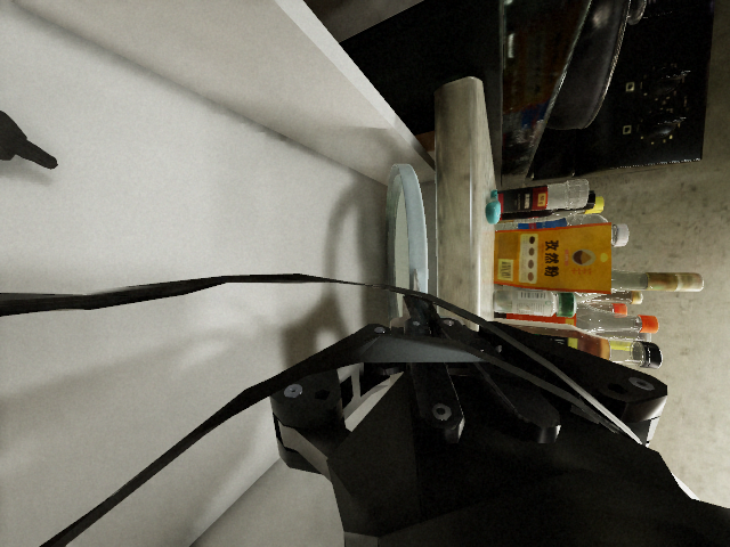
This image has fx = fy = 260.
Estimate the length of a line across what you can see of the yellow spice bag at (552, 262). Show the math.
Actual span: about 11.4 cm
Edge pixels: (552, 227), (552, 290)
Span in pixels = 290 - 227 = 63 px
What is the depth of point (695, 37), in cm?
45.2
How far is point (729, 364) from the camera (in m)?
0.54
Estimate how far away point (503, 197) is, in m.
0.48
